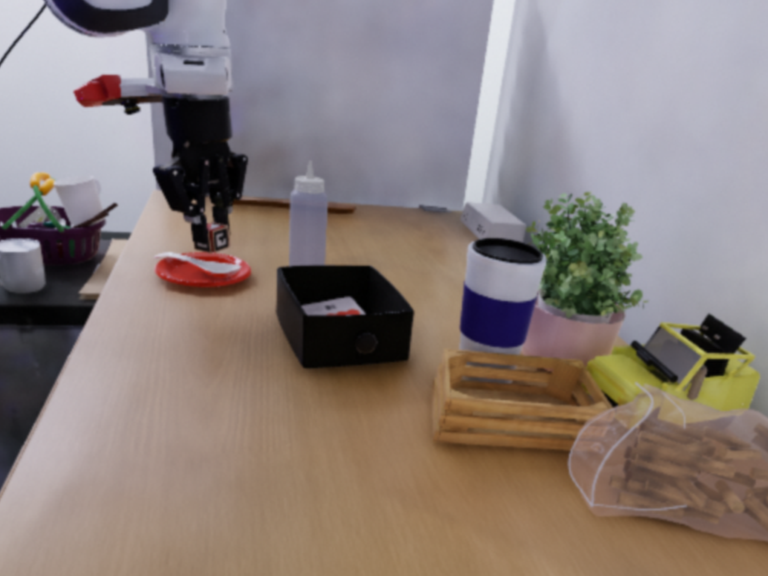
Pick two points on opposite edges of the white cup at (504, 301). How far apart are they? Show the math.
Actual size ~ 8.1 cm
Opposite edges: (462, 294), (533, 307)
Size in the image = sqrt((533 - 462)**2 + (307 - 294)**2) = 72 px
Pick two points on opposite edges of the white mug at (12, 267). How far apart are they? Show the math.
Actual size ~ 9.6 cm
Opposite edges: (9, 240), (16, 293)
Size in the image = sqrt((16 - 9)**2 + (293 - 240)**2) = 53 px
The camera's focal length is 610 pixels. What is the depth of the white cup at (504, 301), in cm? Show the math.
Distance from the camera = focal length * actual size / size in the image = 610 * 8.1 / 72 = 68.6 cm
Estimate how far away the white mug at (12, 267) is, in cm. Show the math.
Distance from the camera = focal length * actual size / size in the image = 610 * 9.6 / 53 = 110.5 cm
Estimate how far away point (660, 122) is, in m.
0.895
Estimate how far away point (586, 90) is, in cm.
108.4
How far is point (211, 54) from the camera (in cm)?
67.4
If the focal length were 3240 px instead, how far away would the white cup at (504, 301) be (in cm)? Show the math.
Distance from the camera = focal length * actual size / size in the image = 3240 * 8.1 / 72 = 364.5 cm
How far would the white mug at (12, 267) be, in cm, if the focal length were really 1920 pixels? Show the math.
Distance from the camera = focal length * actual size / size in the image = 1920 * 9.6 / 53 = 347.8 cm
